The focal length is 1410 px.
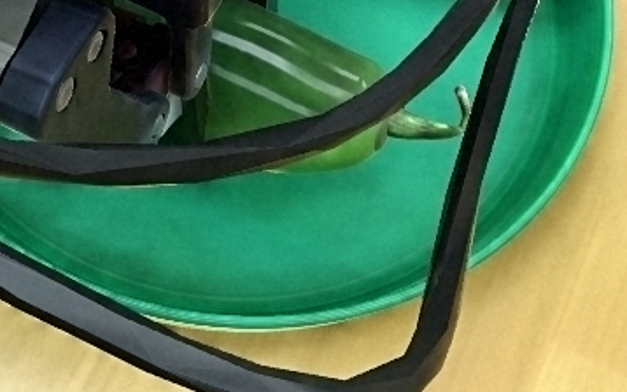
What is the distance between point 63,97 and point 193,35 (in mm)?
49

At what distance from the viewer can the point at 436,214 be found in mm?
344

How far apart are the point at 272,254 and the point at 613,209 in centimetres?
9.0

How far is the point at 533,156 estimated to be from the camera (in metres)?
0.349

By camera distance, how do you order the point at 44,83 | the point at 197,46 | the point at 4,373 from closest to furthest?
the point at 44,83 < the point at 197,46 < the point at 4,373

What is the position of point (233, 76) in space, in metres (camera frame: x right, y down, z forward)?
(-0.017, -0.025, 0.301)

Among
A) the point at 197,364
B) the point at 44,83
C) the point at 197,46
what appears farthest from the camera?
the point at 197,46

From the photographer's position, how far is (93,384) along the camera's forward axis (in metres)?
0.317

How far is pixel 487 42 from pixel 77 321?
265 mm

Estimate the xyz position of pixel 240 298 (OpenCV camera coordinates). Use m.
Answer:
(-0.017, 0.024, 0.327)

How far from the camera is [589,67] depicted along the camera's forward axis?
34.9 cm

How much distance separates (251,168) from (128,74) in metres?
0.111

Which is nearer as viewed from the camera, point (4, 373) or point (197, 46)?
point (197, 46)

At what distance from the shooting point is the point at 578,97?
348 millimetres

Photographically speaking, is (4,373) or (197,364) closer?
(197,364)

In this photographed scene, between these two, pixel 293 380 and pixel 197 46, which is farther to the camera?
pixel 197 46

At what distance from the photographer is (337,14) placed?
362 mm

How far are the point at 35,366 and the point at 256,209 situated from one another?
6.3 centimetres

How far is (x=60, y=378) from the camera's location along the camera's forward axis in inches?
12.45

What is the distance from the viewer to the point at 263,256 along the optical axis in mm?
332

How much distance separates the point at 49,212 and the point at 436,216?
9.2 centimetres

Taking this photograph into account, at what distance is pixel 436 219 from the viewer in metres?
0.343

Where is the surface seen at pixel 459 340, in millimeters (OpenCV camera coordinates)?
(35, 34, 335)
